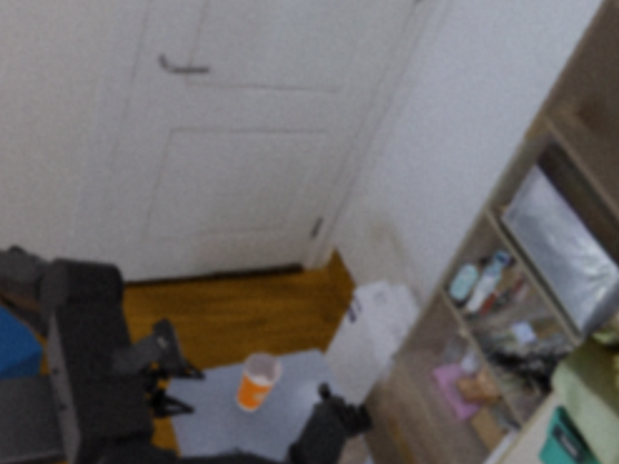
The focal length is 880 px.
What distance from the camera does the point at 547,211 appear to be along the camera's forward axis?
1946mm

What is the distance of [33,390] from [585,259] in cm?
111.3

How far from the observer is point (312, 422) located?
1.72 metres

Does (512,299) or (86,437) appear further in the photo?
(512,299)

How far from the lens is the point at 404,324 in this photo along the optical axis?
275.0 cm

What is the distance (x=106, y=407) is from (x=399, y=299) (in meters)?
1.54

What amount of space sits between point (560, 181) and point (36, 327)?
116.2 cm

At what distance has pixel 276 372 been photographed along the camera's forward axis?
211.8 cm

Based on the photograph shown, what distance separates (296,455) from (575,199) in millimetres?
804

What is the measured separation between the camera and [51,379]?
158.1 centimetres

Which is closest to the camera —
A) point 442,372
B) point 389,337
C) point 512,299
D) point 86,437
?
point 86,437

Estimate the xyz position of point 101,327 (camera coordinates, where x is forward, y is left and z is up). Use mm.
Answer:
(1543, 343, -159)

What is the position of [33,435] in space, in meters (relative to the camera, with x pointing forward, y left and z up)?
(1.505, 0.438, -0.327)

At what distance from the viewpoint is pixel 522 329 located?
2.27m

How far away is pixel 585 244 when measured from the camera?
1848 mm

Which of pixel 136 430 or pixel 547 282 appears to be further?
pixel 547 282

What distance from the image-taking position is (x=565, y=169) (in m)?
1.89
